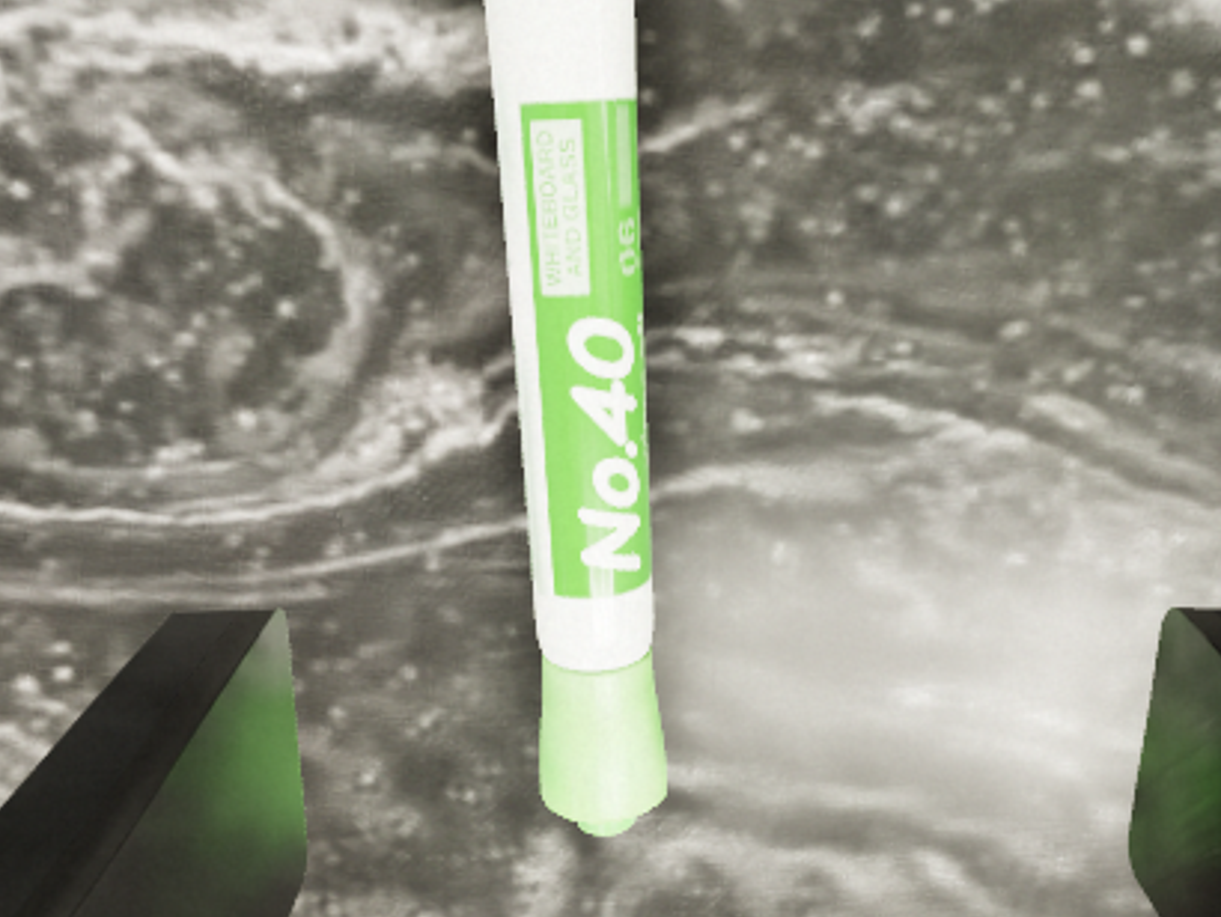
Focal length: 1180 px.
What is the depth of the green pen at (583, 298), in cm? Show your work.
Actual size ≈ 1.6 cm
Opposite edges: (512, 300), (642, 297)
Apparent size = sqrt((642 - 512)^2 + (300 - 297)^2) = 130 px
Depth = focal length * actual size / apparent size = 1180 * 1.6 / 130 = 14.5 cm
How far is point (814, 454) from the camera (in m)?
0.17
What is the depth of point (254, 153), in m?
0.16
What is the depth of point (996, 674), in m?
0.18
